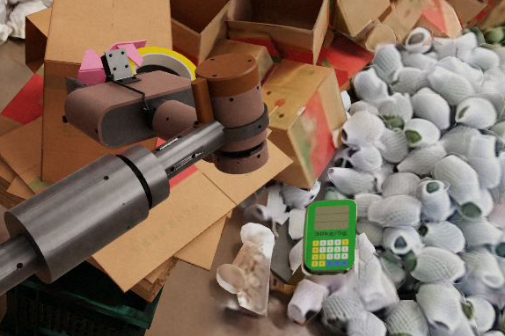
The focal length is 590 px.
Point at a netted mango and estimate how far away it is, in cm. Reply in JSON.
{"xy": [284, 197], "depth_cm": 209.5}
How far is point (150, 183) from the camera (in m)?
0.44
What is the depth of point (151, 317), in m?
1.14
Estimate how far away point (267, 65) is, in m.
2.02
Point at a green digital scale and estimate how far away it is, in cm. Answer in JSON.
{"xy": [328, 250], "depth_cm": 163.0}
